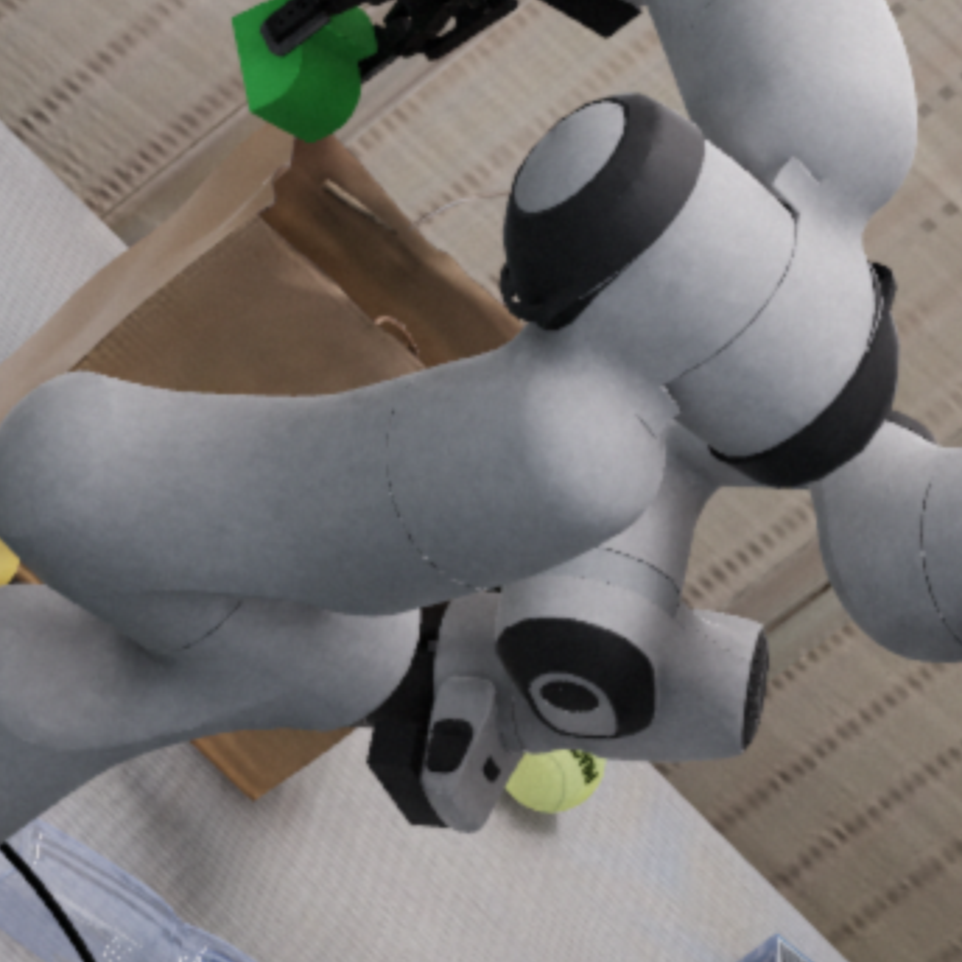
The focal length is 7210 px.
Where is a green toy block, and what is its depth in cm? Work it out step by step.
Position in the image: (309, 99)
Endpoints: (243, 78), (376, 51)
Size in pixels = √((376 − 243)² + (78 − 51)²) = 136 px
True size ≈ 7.7 cm
Depth = focal length × true size ÷ size in pixels = 7210 × 7.7 ÷ 136 = 408.2 cm
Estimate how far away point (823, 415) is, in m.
3.40
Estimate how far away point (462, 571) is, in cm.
342.8
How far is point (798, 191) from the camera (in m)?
3.41
